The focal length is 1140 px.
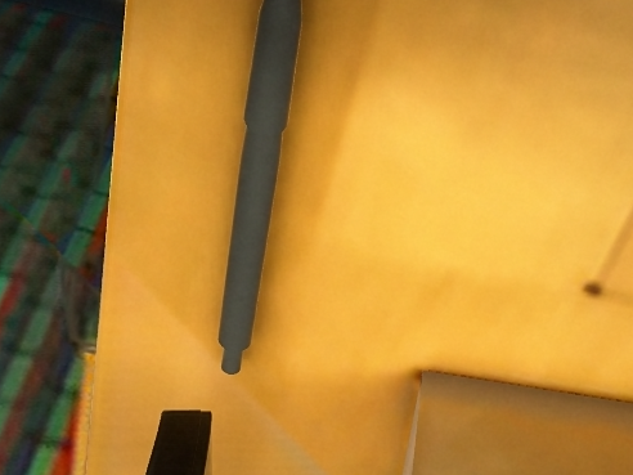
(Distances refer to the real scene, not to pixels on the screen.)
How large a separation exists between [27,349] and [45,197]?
16.3cm

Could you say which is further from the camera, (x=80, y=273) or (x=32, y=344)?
(x=80, y=273)

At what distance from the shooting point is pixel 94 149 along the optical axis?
3.290ft

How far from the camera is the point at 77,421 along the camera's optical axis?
0.80 m

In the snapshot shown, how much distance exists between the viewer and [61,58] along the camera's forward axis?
1.09m

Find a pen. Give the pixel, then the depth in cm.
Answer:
(255,214), 29.5 cm

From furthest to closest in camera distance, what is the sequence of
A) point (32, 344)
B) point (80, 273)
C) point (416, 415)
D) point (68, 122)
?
point (68, 122), point (80, 273), point (32, 344), point (416, 415)

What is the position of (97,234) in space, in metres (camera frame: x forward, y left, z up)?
(0.930, 0.179, 0.002)

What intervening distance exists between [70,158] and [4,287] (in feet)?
0.52

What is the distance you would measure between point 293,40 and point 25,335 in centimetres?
63.3

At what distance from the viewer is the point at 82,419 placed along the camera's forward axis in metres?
0.80

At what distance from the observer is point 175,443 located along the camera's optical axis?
145 millimetres

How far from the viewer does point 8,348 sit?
2.733 ft

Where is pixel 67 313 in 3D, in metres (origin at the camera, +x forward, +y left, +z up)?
(0.866, 0.190, -0.058)

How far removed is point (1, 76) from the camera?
1.05 metres

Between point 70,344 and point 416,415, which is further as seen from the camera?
point 70,344

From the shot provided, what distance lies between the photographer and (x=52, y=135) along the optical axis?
1006 mm

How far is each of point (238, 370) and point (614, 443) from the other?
11.2 cm
